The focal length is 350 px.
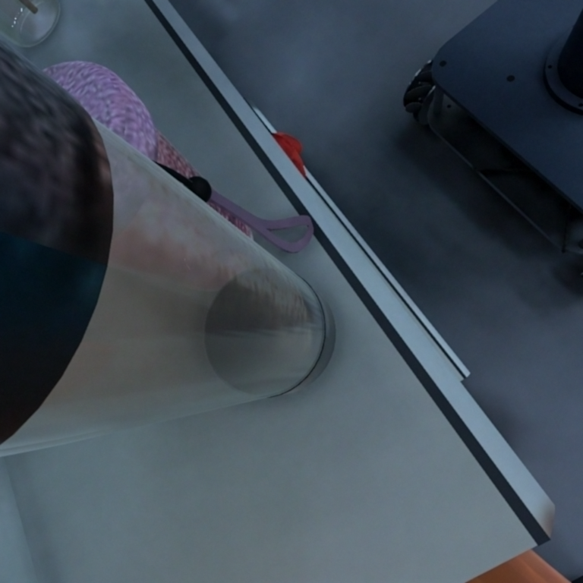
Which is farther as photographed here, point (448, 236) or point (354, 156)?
point (354, 156)

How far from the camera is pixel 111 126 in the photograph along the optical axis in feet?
0.392

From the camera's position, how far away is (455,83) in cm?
65.7

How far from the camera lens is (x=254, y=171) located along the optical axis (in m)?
0.258

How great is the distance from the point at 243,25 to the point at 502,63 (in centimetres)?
93.4

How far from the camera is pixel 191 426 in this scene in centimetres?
23.5

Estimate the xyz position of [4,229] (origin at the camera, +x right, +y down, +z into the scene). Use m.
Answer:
(-0.032, -0.007, 0.039)

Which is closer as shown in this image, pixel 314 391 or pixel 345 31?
pixel 314 391

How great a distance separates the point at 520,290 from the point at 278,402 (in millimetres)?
784

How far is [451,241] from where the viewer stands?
86.3 cm

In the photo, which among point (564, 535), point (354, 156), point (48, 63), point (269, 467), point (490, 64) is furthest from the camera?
point (354, 156)

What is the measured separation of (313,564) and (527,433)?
0.743 m

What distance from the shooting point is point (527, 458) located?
733 mm

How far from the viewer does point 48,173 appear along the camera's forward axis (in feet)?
0.145

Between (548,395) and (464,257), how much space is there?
0.341 m

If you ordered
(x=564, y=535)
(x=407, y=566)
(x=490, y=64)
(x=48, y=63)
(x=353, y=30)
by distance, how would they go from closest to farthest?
(x=407, y=566), (x=48, y=63), (x=490, y=64), (x=564, y=535), (x=353, y=30)

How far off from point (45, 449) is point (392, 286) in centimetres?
64.4

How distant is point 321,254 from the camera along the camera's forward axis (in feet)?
0.752

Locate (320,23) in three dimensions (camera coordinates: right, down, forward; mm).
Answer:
(92, -844, 1111)

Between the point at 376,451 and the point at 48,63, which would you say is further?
the point at 48,63

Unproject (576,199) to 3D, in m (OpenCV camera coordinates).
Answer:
(0.452, -0.146, 0.560)

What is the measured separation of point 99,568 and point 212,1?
162.2 centimetres

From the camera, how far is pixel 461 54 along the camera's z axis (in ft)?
2.182
